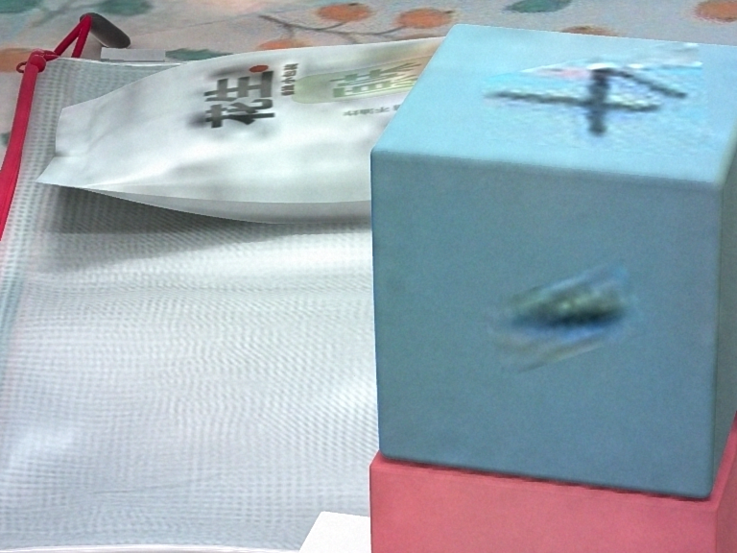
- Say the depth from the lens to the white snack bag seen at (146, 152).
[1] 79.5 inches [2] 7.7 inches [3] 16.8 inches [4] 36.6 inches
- 4
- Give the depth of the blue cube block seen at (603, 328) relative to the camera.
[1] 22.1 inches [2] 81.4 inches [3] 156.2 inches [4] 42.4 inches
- 1
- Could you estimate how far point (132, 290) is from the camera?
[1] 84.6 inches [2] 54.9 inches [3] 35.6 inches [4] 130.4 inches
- 3
